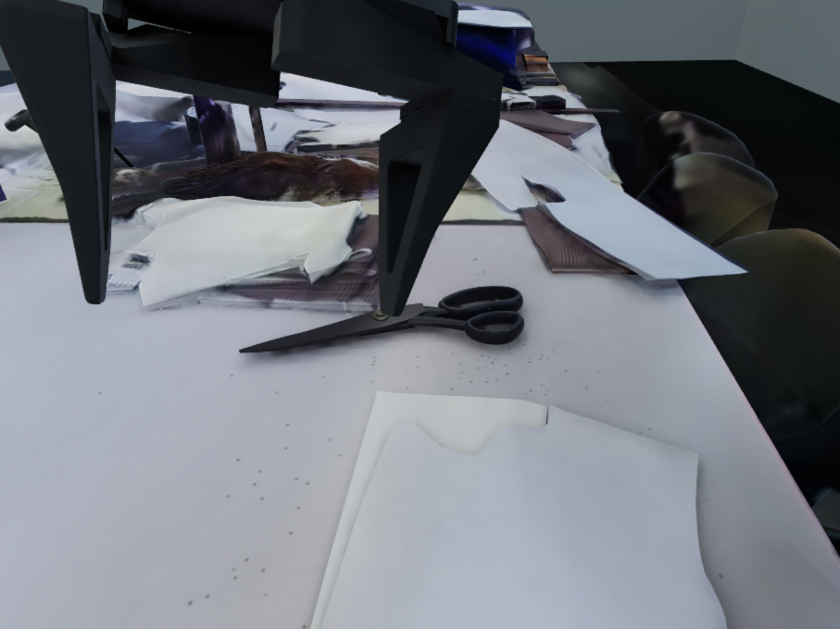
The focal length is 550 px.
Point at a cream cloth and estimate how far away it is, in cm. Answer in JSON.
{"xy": [251, 232], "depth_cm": 66.0}
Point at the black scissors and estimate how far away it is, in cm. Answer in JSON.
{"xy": [354, 327], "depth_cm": 53.9}
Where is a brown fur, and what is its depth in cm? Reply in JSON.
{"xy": [343, 180], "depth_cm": 85.8}
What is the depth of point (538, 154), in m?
0.969
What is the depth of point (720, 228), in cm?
176.4
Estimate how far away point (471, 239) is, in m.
0.734
